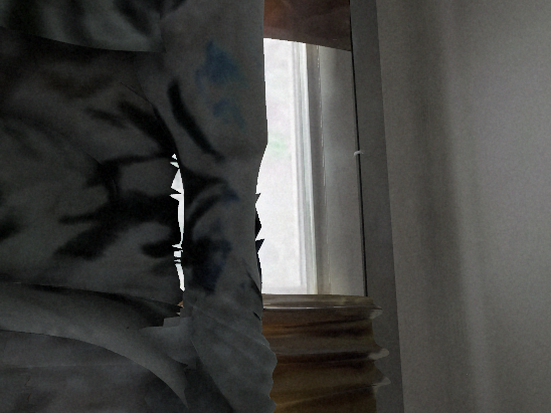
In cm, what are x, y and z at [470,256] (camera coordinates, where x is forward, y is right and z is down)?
(124.7, 67.8, 18.3)

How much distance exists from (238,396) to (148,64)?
0.109 m

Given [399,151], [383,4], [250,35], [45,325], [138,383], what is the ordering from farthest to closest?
[383,4] > [399,151] > [138,383] > [250,35] > [45,325]

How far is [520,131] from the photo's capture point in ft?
3.620

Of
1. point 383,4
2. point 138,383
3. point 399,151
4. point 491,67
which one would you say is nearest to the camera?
point 138,383

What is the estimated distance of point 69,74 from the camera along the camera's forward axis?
10.2 centimetres

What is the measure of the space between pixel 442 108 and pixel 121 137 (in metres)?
1.506

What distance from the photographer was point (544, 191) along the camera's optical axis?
102.4 cm

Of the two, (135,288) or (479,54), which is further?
(479,54)

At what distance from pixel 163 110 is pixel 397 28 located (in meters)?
1.726

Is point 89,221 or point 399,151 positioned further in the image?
point 399,151

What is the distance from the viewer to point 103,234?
0.380 feet

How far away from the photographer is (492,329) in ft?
3.764

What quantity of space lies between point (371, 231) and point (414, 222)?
0.600 feet

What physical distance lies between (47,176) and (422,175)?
1.490 metres

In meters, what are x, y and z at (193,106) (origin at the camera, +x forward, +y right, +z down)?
(0.100, -0.025, -0.029)

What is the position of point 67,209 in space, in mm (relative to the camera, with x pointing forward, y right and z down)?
(107, -70, 1)

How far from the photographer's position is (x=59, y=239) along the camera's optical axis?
4.22 inches

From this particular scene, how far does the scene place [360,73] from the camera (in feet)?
4.942

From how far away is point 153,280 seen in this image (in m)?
0.117

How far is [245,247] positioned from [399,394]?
4.828ft

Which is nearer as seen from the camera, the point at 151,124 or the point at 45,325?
the point at 45,325

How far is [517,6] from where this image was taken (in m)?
1.140
